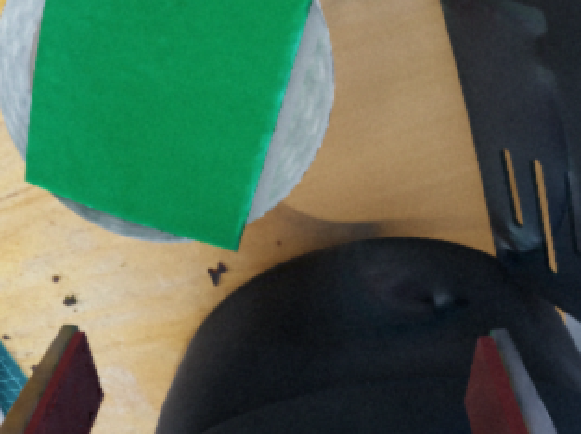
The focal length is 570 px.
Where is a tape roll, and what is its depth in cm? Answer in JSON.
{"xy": [307, 91], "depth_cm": 16.7}
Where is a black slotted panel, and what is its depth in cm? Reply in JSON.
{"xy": [561, 84], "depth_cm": 20.1}
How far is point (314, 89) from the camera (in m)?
0.167
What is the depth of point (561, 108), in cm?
20.7
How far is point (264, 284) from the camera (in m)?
0.291
